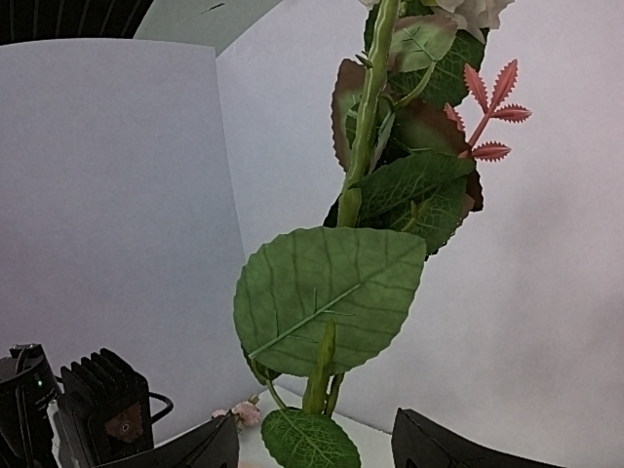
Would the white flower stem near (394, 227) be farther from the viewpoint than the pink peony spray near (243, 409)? no
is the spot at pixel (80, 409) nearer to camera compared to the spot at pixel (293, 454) no
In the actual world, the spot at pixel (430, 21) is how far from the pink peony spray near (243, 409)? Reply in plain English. The real-world distance between the spot at pixel (430, 21) and the pink peony spray near (243, 409) is approximately 75.7 cm.
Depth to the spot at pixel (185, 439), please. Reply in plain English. Measured from the camera, the spot at pixel (185, 439) is 5.2 cm away.
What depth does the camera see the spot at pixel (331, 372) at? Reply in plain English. The camera is separated from the spot at pixel (331, 372) by 6.2 cm.
